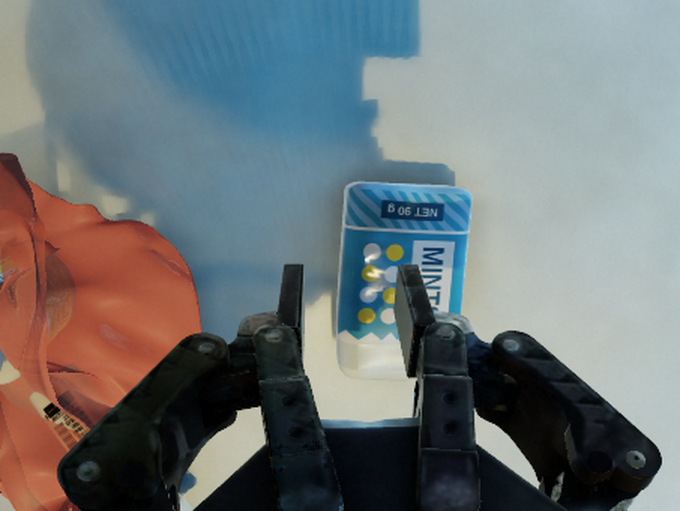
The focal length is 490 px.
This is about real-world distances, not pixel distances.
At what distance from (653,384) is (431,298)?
0.199 m

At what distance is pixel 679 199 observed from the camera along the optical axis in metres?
0.259

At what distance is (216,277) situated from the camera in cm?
26.0

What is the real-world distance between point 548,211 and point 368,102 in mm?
116

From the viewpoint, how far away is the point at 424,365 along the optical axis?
123 mm

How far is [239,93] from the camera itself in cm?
24.0

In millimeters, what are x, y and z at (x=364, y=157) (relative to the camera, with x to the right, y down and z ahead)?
(13, -50, 249)

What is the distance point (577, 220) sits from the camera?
259 mm

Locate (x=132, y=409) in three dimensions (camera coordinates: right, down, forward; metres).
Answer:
(-0.048, 0.036, 0.104)

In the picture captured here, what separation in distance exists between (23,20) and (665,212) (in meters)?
0.408

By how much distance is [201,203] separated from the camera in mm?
251

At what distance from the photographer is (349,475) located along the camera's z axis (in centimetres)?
9.4

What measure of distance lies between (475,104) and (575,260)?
108 millimetres

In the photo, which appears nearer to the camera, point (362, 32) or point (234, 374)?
point (234, 374)

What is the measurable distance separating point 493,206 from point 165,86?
18.6 cm

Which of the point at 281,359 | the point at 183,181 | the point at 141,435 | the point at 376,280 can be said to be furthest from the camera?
the point at 183,181

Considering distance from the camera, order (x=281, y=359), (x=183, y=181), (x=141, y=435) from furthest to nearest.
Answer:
(x=183, y=181) > (x=281, y=359) > (x=141, y=435)

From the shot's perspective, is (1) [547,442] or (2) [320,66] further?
(2) [320,66]

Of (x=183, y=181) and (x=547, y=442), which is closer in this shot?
(x=547, y=442)

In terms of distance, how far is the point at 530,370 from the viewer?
12.0cm

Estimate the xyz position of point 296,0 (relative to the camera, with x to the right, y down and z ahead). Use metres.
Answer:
(-0.022, -0.132, 0.230)

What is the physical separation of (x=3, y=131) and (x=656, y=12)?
40.4 centimetres

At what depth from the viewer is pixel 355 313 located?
225mm
